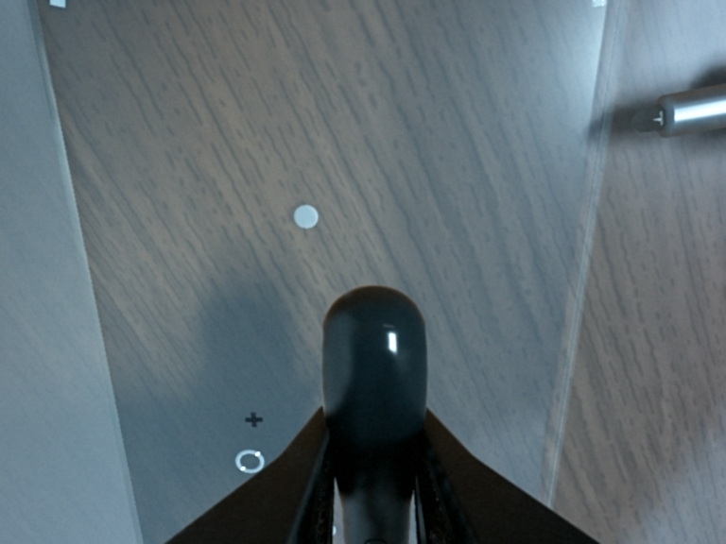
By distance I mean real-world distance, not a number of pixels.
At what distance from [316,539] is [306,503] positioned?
0.011 m

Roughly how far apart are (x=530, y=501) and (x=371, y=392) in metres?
0.036

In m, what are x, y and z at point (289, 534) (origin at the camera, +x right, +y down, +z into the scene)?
(-0.010, 0.036, 0.077)

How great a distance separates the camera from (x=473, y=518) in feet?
0.266

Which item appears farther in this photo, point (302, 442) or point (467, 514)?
point (302, 442)

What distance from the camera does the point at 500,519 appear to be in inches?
3.17

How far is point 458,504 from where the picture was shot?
0.283ft

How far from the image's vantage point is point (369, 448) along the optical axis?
0.384 ft

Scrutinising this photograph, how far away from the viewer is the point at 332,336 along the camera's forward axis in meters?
0.109

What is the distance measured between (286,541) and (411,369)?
0.142 ft

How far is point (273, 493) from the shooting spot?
89 mm

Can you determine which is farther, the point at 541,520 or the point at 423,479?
the point at 423,479

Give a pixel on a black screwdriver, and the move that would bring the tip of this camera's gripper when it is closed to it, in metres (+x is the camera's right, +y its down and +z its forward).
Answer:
[354, 366], offset (-0.004, -0.021, -0.034)

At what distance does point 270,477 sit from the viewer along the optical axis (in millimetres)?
95

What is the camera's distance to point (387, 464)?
119 mm

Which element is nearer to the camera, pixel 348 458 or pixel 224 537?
pixel 224 537

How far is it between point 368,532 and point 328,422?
0.109ft

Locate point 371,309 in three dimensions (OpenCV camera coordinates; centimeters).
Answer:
(0.2, 0.7, 10.8)
